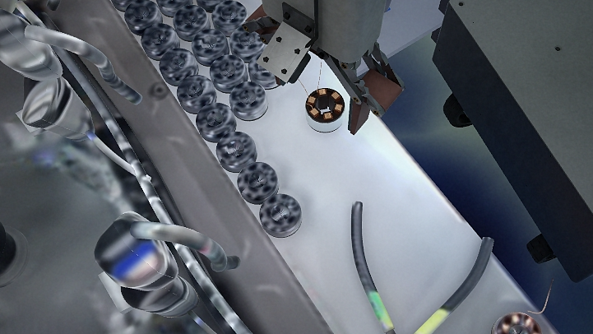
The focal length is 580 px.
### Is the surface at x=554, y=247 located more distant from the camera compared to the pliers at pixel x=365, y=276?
yes

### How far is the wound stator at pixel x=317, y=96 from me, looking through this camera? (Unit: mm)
527 mm

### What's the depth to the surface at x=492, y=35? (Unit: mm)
1085 mm

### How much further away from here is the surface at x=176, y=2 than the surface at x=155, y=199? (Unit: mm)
106 mm

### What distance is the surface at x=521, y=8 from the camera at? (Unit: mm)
1108 mm

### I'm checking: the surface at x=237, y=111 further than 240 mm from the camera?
yes

